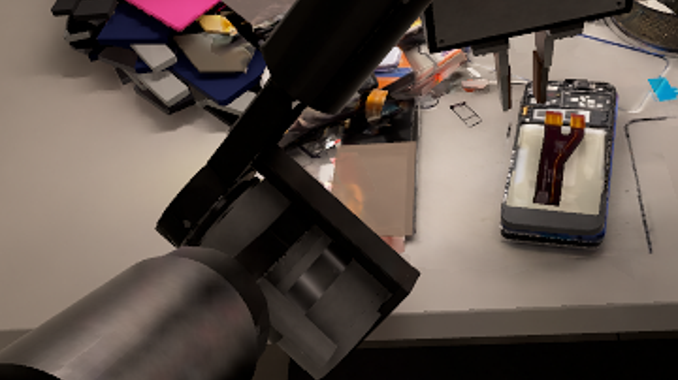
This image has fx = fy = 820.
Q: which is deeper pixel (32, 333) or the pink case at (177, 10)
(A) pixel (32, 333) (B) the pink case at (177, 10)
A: B
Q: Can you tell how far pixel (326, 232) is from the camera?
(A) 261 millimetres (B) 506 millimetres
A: B
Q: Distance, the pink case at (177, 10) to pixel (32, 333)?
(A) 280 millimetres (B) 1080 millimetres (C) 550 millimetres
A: C
